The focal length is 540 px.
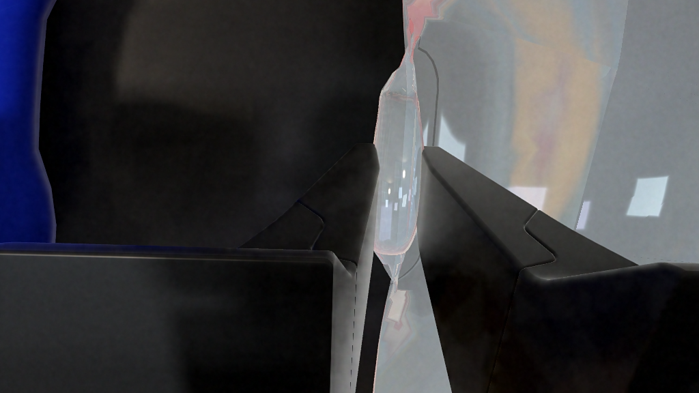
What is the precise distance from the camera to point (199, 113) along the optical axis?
0.116 meters

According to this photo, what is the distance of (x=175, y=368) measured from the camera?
41 millimetres

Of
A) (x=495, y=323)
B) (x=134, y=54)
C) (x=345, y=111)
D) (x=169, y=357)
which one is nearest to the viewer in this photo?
(x=169, y=357)

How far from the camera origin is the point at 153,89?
11.1cm

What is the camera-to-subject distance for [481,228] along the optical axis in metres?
0.071

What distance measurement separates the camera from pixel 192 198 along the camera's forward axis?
4.73 inches

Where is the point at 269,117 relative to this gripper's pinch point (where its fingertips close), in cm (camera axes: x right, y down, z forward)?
(-2.6, -1.2, 1.1)

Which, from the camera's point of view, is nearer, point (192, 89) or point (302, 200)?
point (302, 200)

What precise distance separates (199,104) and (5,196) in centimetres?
4.2

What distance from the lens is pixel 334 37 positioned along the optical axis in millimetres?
123

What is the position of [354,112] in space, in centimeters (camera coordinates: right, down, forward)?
(0.1, -2.0, 13.0)

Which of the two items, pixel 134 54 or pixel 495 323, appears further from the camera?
pixel 134 54

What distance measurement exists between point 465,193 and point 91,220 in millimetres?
78

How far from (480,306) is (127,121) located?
0.261 feet

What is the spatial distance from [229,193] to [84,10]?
0.152 feet

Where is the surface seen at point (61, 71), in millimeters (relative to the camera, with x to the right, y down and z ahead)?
(-55, -24, 104)

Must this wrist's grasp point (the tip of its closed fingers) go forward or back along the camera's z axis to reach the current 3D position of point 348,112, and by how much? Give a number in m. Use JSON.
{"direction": "forward", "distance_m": 0.018}

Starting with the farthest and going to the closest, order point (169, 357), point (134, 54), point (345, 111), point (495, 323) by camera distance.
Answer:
point (345, 111) > point (134, 54) > point (495, 323) > point (169, 357)

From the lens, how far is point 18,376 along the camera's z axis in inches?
1.64

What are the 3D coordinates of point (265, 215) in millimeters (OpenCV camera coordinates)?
(-20, 5, 128)

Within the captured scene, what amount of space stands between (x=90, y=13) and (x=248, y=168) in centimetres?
4.4

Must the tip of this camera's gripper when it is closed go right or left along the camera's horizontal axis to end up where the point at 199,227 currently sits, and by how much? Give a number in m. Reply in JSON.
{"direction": "left", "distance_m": 0.042}

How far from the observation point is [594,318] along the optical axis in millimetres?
46

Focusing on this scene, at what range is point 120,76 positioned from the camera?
0.354ft

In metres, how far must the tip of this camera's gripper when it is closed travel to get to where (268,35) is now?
0.040

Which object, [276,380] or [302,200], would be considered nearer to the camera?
[276,380]
